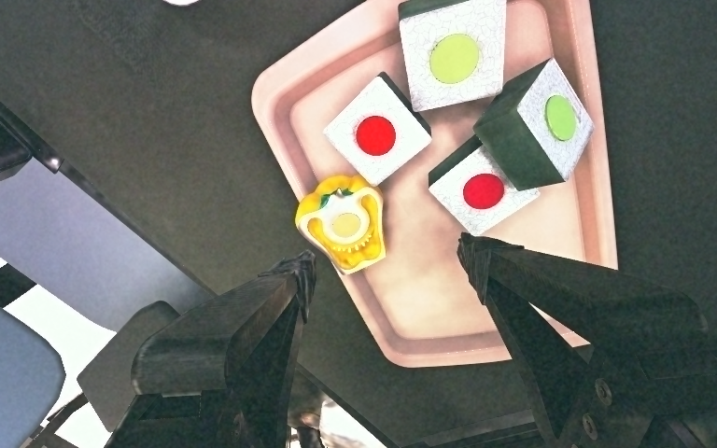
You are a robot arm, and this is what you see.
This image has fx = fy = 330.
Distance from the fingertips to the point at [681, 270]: 17 cm.
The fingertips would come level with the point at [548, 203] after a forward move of 4 cm.
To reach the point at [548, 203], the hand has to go right.
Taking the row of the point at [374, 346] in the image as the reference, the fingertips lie above it.
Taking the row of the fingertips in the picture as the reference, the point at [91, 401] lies below it.
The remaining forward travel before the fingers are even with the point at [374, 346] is 5 cm.
